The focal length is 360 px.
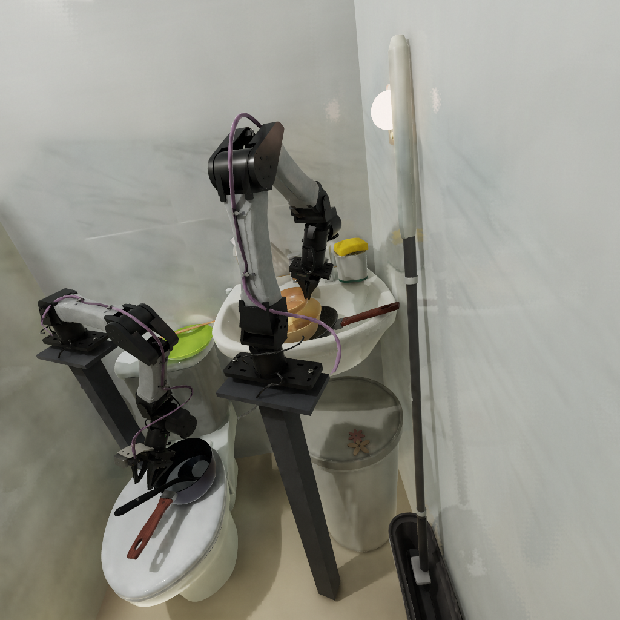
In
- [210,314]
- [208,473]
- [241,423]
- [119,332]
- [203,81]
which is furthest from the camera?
[241,423]

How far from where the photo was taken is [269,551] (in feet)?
4.17

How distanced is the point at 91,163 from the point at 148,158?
6.25 inches

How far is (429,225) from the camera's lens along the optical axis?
612 mm

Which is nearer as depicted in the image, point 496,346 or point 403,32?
point 496,346

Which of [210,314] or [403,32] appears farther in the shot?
[210,314]

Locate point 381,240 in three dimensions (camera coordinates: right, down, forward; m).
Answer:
(0.207, -0.202, 1.038)

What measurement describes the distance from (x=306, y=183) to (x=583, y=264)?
0.54 meters

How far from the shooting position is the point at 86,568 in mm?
1176

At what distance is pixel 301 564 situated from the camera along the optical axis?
1.22 metres

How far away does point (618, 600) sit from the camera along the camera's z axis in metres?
0.31

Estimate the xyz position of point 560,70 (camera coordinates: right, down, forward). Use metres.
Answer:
(0.190, -0.181, 0.270)

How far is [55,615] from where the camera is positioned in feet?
3.38

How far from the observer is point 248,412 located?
1295 millimetres

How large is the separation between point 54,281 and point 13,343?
0.23 meters

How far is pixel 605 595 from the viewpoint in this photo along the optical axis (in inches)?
12.66

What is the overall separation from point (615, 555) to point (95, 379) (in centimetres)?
111.2
